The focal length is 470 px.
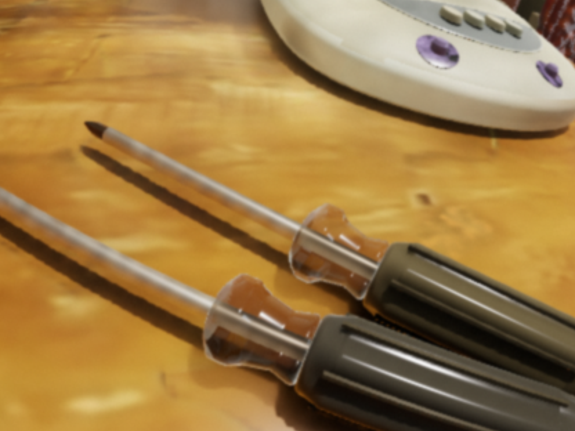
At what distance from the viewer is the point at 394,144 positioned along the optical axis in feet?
0.69

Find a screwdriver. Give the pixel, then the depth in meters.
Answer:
(368, 370), 0.097 meters

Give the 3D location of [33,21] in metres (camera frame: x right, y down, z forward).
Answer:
(-0.160, -0.117, 0.246)

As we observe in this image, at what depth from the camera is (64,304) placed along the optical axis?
12.1cm

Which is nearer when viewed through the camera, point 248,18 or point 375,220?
point 375,220

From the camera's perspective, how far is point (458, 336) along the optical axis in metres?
0.12

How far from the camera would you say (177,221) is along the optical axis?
0.15 m

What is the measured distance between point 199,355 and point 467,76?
0.18 meters

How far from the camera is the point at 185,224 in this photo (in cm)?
15.2

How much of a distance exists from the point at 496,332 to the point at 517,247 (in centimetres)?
7.3

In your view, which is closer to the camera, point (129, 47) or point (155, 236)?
point (155, 236)

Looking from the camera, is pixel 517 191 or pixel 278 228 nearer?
pixel 278 228

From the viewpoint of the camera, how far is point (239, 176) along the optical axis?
0.570ft

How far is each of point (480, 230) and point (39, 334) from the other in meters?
0.16

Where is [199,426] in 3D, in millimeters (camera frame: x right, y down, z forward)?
(-22, 50, 104)

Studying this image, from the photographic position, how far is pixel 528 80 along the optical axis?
229 millimetres

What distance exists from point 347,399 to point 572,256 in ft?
0.44

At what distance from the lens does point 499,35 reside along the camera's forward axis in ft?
0.82
